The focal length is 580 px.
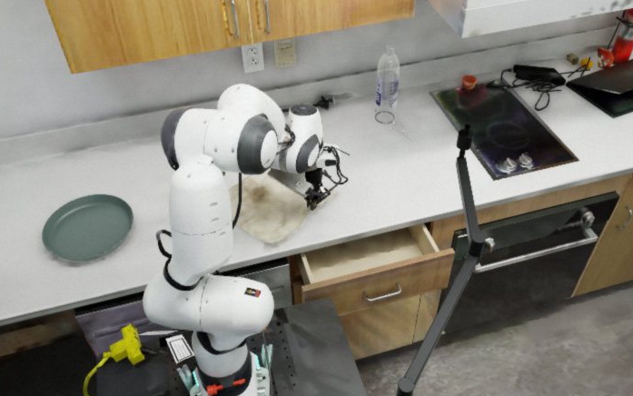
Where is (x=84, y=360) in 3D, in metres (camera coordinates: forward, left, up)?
(2.386, 0.939, -0.652)

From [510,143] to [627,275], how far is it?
0.970 meters

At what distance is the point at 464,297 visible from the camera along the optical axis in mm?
2123

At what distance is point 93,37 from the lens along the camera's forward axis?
53.16 inches

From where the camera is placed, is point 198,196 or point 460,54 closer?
point 198,196

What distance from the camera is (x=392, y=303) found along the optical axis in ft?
6.720

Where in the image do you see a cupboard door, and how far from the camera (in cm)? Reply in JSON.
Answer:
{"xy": [624, 247], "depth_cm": 226.1}

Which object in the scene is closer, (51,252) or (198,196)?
(198,196)

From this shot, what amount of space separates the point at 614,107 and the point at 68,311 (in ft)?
6.231

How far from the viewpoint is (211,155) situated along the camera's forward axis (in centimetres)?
102.3

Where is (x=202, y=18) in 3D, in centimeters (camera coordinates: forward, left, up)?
(139.3, 27.6, 43.6)

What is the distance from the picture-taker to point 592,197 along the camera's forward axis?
6.405 feet

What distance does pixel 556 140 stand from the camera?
1940 millimetres

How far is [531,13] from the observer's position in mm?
1361

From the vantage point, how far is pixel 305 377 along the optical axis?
145.6 centimetres

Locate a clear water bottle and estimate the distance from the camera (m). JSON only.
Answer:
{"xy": [390, 94], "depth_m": 1.935}

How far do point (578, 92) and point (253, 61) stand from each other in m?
1.194

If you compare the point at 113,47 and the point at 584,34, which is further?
the point at 584,34

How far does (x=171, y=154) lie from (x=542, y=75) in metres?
1.625
